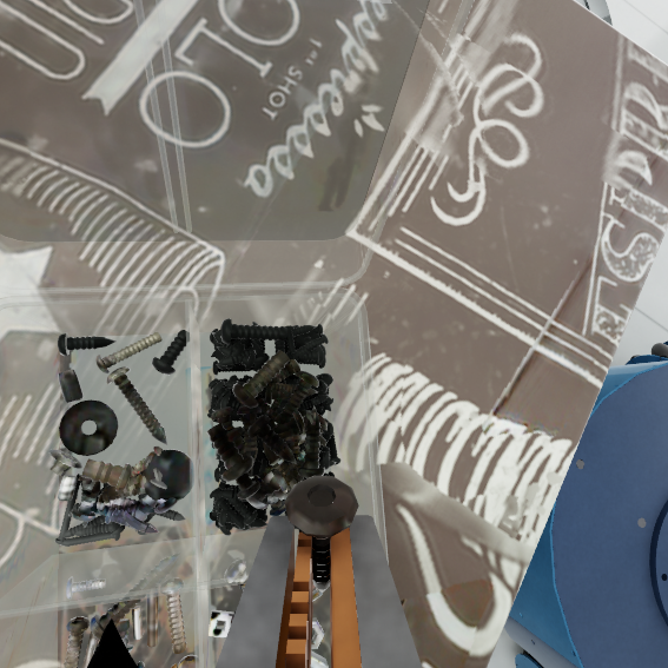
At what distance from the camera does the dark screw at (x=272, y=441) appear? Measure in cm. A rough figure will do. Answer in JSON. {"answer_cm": 13}
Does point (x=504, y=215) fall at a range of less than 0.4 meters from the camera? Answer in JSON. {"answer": true}
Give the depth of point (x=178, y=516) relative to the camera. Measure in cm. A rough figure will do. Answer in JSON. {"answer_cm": 13}
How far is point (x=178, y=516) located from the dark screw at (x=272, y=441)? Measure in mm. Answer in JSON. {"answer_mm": 35}
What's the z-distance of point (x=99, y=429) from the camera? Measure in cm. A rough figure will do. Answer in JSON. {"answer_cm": 13}
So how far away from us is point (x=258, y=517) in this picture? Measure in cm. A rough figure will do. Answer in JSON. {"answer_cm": 13}
